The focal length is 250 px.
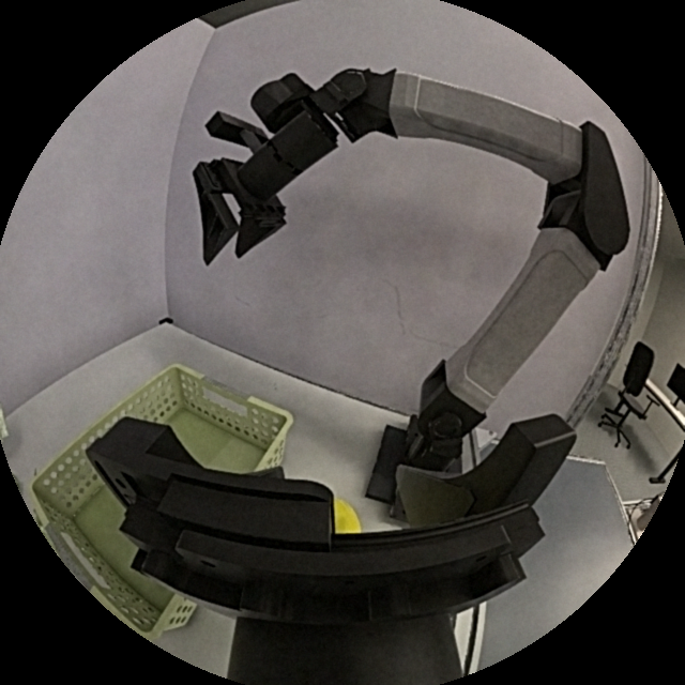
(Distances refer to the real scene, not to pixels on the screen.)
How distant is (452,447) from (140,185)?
792mm

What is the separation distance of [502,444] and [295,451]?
0.33 meters

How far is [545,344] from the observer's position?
0.34 m

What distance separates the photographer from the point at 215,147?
36.8 centimetres

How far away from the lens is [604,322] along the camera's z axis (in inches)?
11.05

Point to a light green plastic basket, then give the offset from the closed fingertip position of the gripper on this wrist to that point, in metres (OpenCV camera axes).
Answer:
[223,450], offset (-0.165, 0.066, 0.148)

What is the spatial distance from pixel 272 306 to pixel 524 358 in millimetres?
444

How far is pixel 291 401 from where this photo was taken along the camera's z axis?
41.9cm

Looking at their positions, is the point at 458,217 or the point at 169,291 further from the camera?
the point at 169,291

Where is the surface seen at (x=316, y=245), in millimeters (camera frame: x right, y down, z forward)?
(-46, -171, 408)

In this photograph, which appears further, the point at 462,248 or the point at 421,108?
the point at 462,248

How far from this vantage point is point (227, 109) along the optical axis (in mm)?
321

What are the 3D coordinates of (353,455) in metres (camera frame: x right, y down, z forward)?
(0.017, 0.168, 0.340)

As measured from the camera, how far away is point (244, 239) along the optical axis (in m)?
0.30

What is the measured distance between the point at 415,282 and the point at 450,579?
1.309ft

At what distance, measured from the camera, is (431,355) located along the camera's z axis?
16.80 inches

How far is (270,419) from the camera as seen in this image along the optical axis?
0.935ft

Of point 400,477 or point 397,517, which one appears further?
point 397,517
